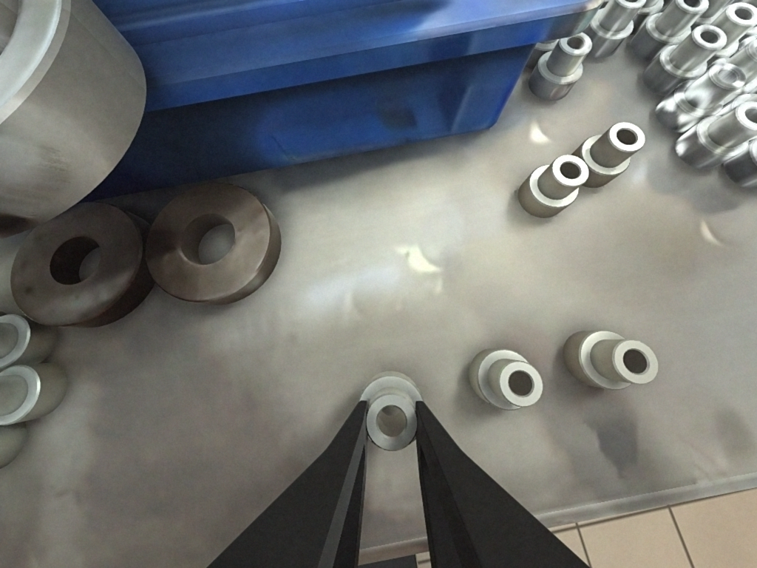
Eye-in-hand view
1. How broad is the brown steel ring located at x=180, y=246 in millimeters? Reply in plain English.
Side to side, the width of the brown steel ring located at x=180, y=246 is about 73 mm.
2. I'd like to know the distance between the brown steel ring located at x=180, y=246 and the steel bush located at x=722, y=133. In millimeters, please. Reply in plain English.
The vector from the brown steel ring located at x=180, y=246 to the steel bush located at x=722, y=133 has a length of 322 mm.
